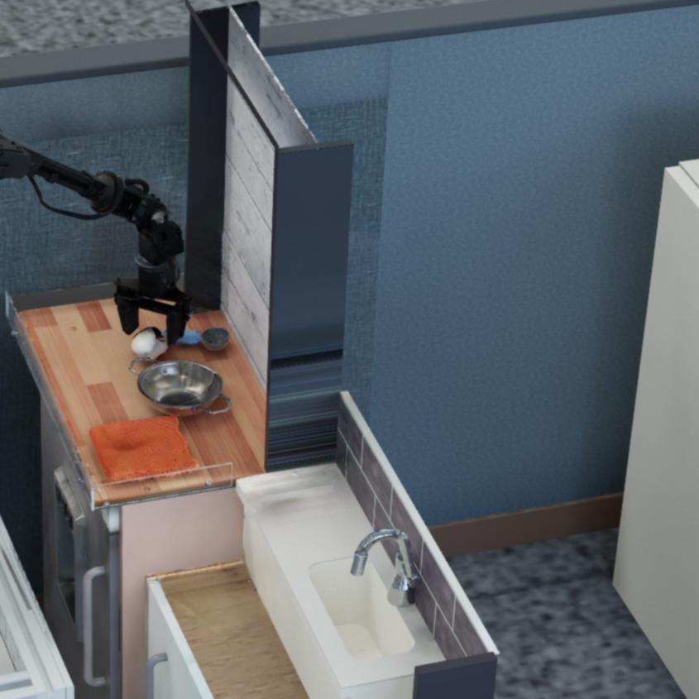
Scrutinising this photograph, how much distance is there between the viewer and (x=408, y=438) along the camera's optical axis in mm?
3825

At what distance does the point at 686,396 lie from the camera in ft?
11.552

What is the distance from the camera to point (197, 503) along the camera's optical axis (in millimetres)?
3161

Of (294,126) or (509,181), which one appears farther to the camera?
(509,181)

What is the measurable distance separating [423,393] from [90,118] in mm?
677

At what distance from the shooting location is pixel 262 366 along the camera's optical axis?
10.804 ft

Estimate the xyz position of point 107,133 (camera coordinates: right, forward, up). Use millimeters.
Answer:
(-297, 3398, 265)

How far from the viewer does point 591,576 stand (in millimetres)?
3940

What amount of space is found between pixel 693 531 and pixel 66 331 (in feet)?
2.784

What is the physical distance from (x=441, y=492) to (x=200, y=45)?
0.931m

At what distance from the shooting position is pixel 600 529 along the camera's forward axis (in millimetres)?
4029

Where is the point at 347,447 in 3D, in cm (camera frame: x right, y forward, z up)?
(-0.3, 313.9, -11.1)

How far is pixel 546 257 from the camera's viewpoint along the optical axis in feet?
12.236

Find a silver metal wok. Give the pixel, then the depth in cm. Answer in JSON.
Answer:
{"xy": [165, 388], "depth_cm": 328.9}

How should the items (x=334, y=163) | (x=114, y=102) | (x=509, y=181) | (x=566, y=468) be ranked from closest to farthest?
(x=334, y=163) < (x=114, y=102) < (x=509, y=181) < (x=566, y=468)

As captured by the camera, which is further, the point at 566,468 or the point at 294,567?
the point at 566,468

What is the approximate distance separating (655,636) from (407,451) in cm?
42.7

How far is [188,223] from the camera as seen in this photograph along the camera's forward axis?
10.991 ft
